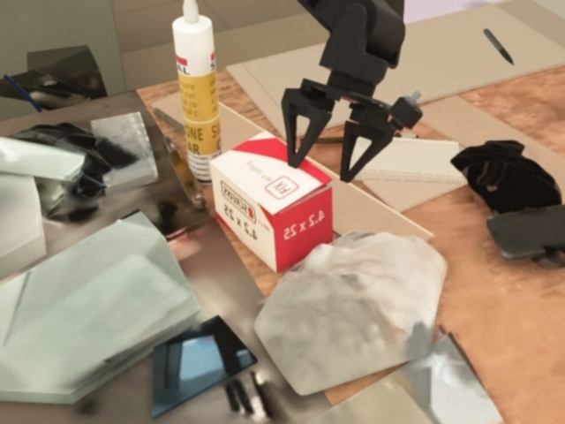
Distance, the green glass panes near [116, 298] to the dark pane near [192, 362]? approximately 0.126 m
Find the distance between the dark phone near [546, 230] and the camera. approximately 0.950 m
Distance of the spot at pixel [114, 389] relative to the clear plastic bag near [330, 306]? approximately 0.237 m
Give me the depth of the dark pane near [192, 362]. approximately 0.840 m
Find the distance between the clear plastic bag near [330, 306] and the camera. approximately 0.865 m
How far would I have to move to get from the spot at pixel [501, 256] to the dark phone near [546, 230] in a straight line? approximately 0.069 m
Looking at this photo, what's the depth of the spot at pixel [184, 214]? approximately 1.044 m
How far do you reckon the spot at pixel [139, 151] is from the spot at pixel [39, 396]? approximately 0.424 m
